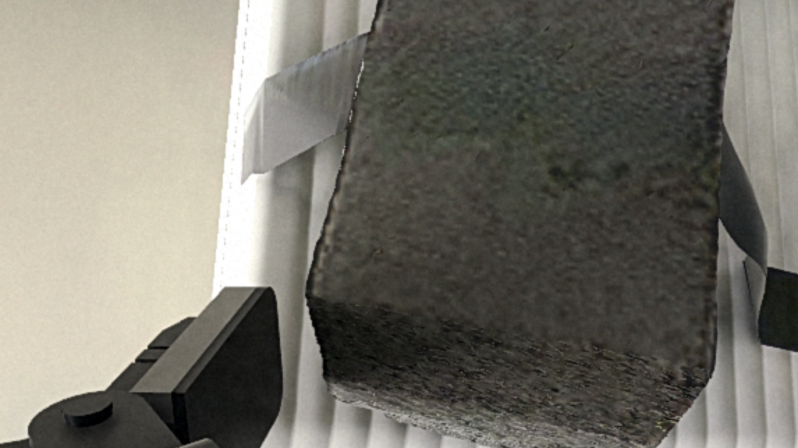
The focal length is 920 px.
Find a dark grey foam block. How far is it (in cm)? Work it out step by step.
Location: (500, 124)
Endpoints: (351, 113), (718, 199)
Span in the image = sqrt((718 - 351)^2 + (199 - 113)^2) = 377 px
Actual span ≈ 5.9 cm
Distance = focal length * actual span / span in the image = 920 * 5.9 / 377 = 14.4 cm
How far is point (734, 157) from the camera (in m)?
0.176
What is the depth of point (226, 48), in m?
1.100
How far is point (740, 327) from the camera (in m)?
0.222
